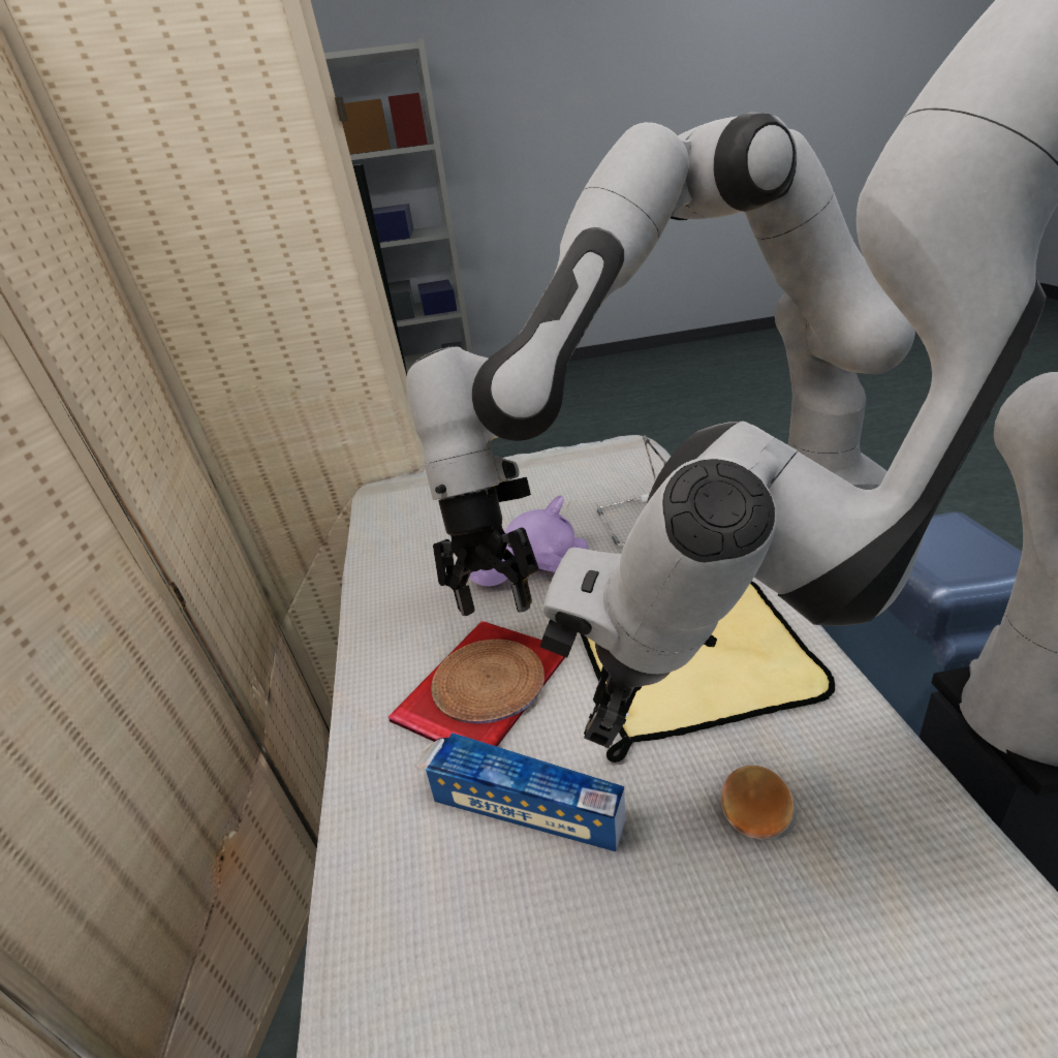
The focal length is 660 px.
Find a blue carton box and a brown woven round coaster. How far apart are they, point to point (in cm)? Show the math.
Blue carton box: at (478, 788), depth ≈ 72.1 cm
Brown woven round coaster: at (507, 688), depth ≈ 89.3 cm
Offset in the image plane ≈ 7.3 cm
Depth offset = 89.3 - 72.1 = 17.2 cm
Straight-line distance = √(offset in the image plane² + depth offset²) = √(7.3² + 17.2²) = 18.7 cm
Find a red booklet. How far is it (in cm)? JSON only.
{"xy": [425, 723], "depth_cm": 86.3}
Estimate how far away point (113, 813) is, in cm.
91.6
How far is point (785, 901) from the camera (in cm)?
63.2
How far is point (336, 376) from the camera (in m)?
1.409
